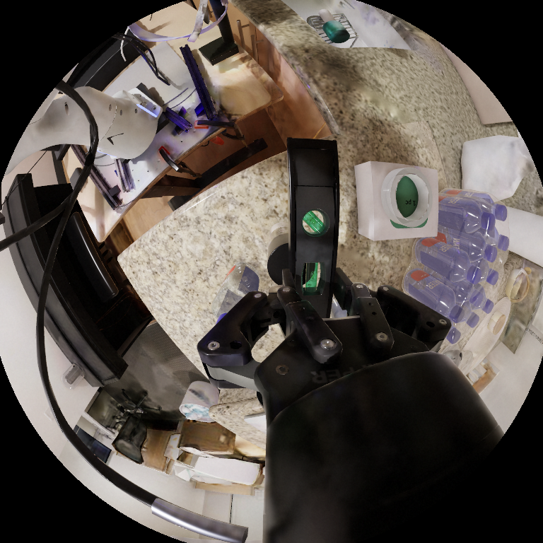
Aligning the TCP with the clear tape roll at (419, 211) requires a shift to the right.
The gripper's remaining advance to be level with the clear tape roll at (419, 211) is 0.13 m.
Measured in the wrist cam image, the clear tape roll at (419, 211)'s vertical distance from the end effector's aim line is 0.07 m up.
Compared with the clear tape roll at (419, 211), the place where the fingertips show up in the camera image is lower.
